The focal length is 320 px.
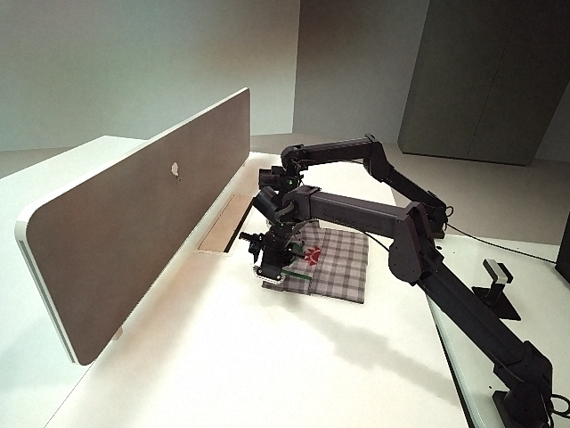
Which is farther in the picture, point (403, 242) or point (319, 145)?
point (319, 145)

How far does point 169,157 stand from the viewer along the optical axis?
78.9cm

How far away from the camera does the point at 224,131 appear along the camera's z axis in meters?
1.177

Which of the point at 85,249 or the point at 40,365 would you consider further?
the point at 40,365

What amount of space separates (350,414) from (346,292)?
0.297 m

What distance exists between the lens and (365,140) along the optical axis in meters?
0.873

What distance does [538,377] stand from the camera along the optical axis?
0.465 metres

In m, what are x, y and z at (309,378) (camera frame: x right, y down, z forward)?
(0.049, 0.317, 0.608)

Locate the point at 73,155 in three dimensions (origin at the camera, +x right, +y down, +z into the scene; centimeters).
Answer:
(-97.8, -27.2, 152.7)

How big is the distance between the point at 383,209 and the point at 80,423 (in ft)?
2.006

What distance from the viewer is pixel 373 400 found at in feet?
1.882

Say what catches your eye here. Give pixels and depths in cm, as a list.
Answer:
- flat pinkish-brown rectangle [227,222]: 108.1 cm

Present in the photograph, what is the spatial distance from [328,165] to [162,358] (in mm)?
1202

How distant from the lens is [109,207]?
592mm

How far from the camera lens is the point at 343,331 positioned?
0.708 metres

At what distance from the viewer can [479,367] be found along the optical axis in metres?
0.634

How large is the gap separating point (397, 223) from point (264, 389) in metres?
0.388

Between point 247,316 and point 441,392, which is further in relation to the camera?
point 247,316
